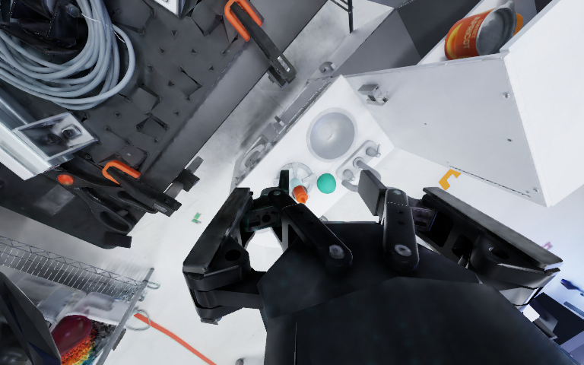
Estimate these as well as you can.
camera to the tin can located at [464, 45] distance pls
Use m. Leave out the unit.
0.31
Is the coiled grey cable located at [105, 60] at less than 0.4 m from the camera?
yes
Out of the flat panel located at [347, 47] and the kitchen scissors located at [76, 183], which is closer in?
kitchen scissors
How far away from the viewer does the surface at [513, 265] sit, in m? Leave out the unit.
0.07
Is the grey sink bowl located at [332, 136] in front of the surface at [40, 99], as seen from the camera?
no
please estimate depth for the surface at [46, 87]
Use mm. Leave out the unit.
220
